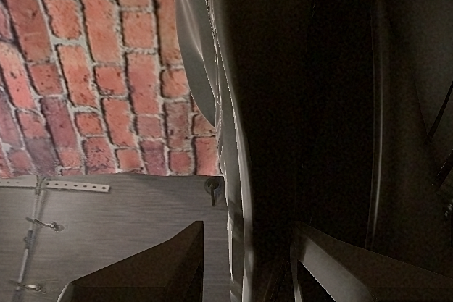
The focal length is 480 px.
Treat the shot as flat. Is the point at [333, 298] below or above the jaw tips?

Below.

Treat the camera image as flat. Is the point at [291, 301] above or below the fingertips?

Below.

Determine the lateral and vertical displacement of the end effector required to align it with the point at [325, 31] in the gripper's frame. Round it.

0.02 metres right / 0.07 metres up.

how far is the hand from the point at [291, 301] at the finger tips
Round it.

Around 0.06 metres.

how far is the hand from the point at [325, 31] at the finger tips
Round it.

Around 0.07 metres.

